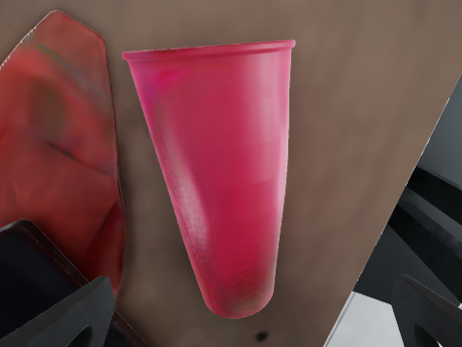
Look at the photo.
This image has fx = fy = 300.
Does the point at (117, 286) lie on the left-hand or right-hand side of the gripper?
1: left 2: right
1: left
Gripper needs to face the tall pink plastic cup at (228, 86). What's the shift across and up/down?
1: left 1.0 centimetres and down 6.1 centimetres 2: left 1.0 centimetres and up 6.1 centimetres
2: left 1.0 centimetres and up 6.1 centimetres
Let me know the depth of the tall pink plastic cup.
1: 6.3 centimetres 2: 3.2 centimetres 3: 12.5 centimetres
3: 12.5 centimetres
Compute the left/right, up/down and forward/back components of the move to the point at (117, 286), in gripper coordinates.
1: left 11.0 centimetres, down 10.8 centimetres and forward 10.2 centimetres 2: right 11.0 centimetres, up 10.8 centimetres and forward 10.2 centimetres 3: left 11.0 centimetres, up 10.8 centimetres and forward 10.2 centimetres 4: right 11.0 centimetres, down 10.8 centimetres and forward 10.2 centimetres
1: left 11.0 centimetres, down 10.8 centimetres and forward 10.2 centimetres
